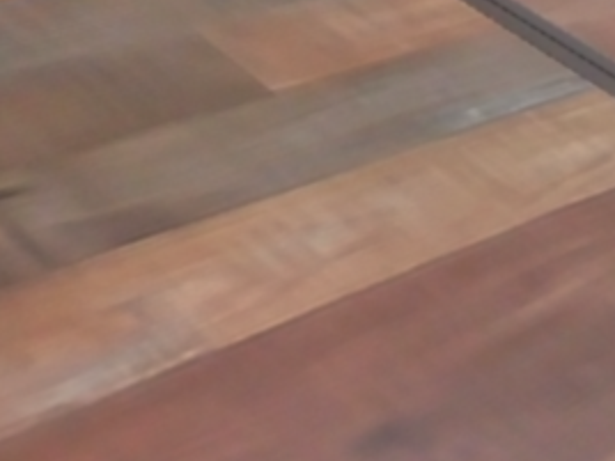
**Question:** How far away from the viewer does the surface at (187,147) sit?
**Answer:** 45.8 centimetres

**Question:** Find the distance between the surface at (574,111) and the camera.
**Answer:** 51.1 centimetres

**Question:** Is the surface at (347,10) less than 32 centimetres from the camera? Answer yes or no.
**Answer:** no

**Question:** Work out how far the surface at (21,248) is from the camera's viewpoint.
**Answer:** 40.3 centimetres

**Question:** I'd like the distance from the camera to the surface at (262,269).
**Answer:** 40.8 centimetres

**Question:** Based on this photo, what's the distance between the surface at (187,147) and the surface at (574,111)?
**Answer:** 15.4 centimetres

